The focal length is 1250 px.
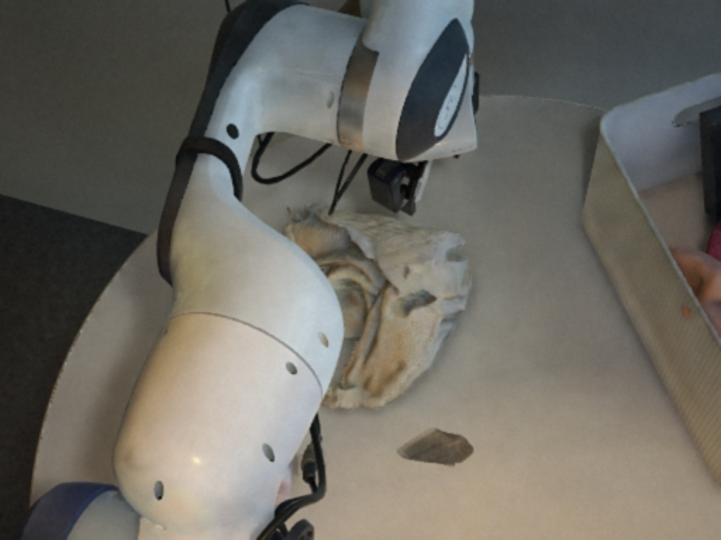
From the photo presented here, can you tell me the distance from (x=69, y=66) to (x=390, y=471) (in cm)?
124.2

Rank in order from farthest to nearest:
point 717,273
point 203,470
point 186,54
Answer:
point 186,54 > point 717,273 > point 203,470

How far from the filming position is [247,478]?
0.71 meters

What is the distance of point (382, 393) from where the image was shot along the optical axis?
1265mm

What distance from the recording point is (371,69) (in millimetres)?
884

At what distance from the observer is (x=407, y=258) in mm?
1265

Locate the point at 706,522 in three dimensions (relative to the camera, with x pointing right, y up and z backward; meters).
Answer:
(0.330, -0.241, -1.196)

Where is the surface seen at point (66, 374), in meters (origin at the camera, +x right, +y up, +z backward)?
(-0.310, -0.111, -1.320)

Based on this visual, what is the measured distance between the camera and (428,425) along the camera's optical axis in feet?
4.15

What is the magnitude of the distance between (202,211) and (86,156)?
1.74 m

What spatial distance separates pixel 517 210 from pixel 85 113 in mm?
1191

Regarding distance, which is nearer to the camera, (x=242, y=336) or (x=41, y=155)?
(x=242, y=336)

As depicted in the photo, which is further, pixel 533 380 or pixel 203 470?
pixel 533 380

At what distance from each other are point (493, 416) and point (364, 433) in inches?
5.20

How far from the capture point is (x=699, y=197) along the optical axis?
137.4 centimetres

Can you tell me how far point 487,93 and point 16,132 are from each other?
42.39 inches

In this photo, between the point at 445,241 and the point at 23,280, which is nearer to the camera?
the point at 445,241

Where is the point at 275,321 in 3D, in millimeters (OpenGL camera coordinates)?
(-51, -31, -744)

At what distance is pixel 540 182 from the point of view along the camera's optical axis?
4.603 feet

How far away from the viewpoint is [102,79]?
86.97 inches

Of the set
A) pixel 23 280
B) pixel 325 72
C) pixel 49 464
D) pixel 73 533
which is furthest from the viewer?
pixel 23 280

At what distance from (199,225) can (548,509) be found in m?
0.56

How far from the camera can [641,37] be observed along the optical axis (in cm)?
165.5
